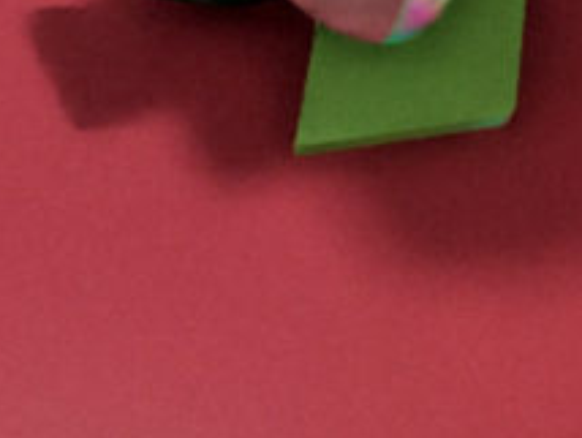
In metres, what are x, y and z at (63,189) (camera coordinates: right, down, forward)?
(-0.034, -0.004, 0.157)

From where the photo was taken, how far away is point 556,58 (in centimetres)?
18.6

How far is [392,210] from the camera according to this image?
0.162 meters

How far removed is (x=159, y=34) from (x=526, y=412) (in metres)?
0.084

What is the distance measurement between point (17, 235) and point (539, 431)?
0.075 meters

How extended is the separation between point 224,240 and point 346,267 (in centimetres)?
1.8

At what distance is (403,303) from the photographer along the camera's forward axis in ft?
0.502

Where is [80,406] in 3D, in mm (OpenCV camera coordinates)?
(-27, 24, 137)

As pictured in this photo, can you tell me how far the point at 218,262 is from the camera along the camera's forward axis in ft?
0.502

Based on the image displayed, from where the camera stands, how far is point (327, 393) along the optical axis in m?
0.143

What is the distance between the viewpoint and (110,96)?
0.169 meters

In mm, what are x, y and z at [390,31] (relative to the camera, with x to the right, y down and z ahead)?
(16, -30, 168)

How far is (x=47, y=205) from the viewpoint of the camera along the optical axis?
0.508ft

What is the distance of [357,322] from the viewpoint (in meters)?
0.150

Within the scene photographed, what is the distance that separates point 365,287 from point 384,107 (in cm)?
3.1

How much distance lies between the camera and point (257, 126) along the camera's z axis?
0.554 ft
